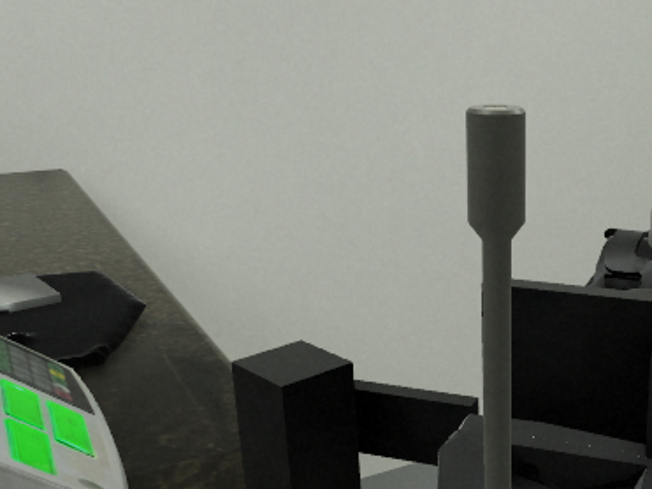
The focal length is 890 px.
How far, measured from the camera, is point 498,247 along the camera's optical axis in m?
0.093

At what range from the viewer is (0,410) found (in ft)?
2.097

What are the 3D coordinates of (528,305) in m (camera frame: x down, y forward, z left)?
(0.014, 0.203, -0.047)

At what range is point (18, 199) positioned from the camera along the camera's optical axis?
5.737ft

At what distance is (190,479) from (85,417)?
0.092m

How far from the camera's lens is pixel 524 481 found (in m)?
0.184

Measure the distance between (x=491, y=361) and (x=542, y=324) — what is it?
111 millimetres

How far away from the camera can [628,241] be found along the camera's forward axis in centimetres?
30.2

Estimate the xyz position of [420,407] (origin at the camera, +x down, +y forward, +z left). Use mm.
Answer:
(45, 243, -26)

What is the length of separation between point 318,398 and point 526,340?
2.42 inches

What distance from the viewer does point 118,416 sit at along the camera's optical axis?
0.815 metres

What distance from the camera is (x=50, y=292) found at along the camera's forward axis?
3.660 feet

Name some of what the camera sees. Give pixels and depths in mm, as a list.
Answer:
- disc spindle (487, 138): 89 mm

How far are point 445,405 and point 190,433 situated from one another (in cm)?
55.8

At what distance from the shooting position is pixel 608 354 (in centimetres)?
19.6
